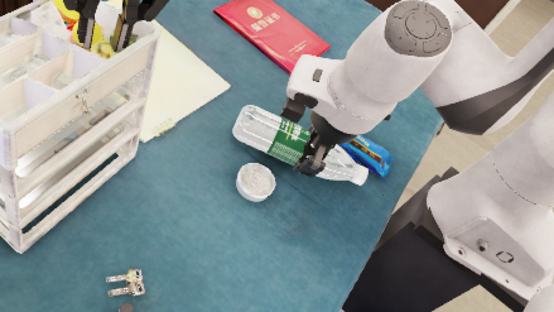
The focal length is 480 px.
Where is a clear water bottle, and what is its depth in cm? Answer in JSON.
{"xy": [260, 135], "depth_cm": 75.3}
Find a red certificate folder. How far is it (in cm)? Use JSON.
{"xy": [293, 39], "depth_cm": 100.7}
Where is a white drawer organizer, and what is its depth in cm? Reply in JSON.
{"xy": [10, 169], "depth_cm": 44.7}
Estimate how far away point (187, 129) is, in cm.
77.8
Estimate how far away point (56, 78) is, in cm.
50.3
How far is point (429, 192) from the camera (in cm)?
81.8
